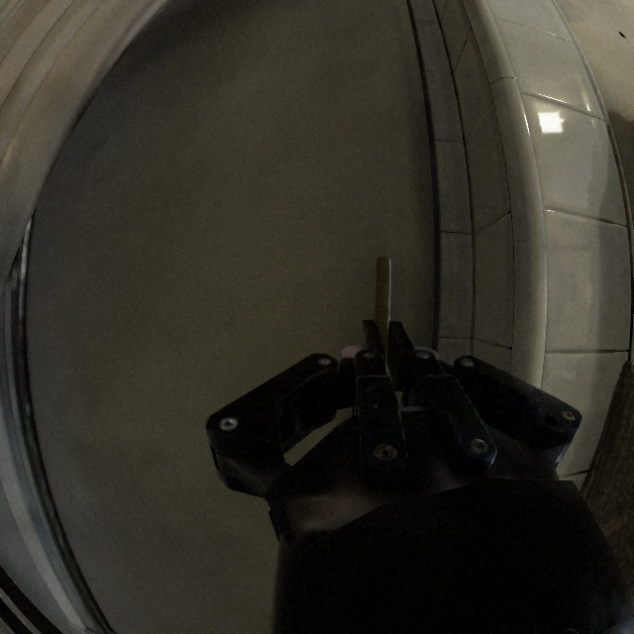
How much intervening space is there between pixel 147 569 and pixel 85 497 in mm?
133

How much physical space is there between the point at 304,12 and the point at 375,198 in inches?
8.03

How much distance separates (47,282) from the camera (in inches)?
12.81

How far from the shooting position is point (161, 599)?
0.273 metres

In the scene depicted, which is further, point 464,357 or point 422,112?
point 422,112

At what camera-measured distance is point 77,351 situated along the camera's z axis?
291 millimetres

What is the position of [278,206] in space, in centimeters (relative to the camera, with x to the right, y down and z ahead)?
(-2.5, -7.2, 19.8)

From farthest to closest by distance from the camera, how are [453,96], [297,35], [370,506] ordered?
[453,96]
[297,35]
[370,506]

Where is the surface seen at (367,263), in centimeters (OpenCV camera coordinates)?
(2.8, -3.1, 17.8)

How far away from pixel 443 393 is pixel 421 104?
0.573 feet

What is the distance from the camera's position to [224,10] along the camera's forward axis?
8.72 inches

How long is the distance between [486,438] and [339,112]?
0.666 ft

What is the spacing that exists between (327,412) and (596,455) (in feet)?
0.850

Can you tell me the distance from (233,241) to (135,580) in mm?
479

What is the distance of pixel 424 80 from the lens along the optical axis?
160 mm

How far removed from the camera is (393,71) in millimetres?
168

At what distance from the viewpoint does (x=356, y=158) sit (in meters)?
0.179

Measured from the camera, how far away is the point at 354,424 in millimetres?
92

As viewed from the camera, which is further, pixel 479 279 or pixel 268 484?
pixel 479 279

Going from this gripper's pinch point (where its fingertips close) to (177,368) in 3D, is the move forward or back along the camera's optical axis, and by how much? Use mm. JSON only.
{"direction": "forward", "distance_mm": 57}

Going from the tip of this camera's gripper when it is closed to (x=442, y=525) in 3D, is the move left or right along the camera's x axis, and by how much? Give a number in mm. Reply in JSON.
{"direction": "left", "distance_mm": 17}

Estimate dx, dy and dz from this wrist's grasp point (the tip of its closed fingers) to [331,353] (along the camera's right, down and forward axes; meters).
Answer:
(-0.026, 0.010, 0.014)

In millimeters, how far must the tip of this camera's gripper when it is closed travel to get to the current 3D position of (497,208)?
172

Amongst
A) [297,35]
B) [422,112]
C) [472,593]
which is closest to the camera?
[472,593]

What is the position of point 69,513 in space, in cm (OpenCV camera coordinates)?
(-41.5, 33.0, 34.8)

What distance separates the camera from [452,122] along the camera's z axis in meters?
0.293

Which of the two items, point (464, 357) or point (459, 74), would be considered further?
point (459, 74)
